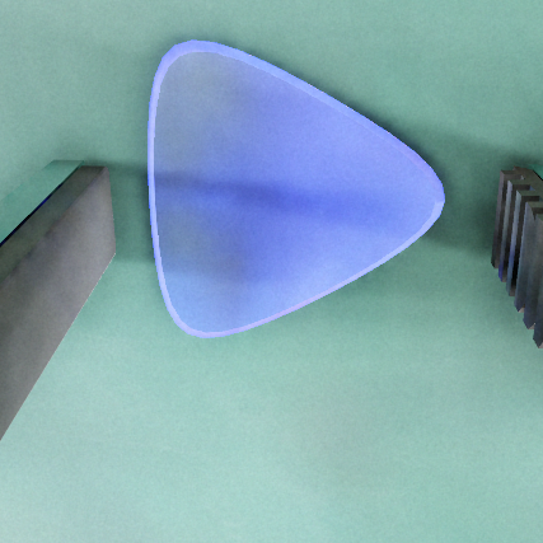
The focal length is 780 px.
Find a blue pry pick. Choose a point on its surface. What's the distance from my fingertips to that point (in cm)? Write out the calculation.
Where the fingertips would meet: pixel (307, 210), depth ≈ 9.7 cm
Blue pry pick: pixel (294, 232), depth ≈ 9.5 cm
Ahead = object depth - fingertip depth = 9.5 - 9.7 = -0.2 cm
Right of the fingertips ≈ -0.2 cm
Down from the fingertips ≈ 0.3 cm
Distance = √(ahead² + right² + down²) = √((-0.2)² + (-0.2)² + 0.3²) = 0.4 cm
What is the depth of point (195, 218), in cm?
9.5
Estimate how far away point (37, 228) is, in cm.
7.3
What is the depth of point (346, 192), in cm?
9.4
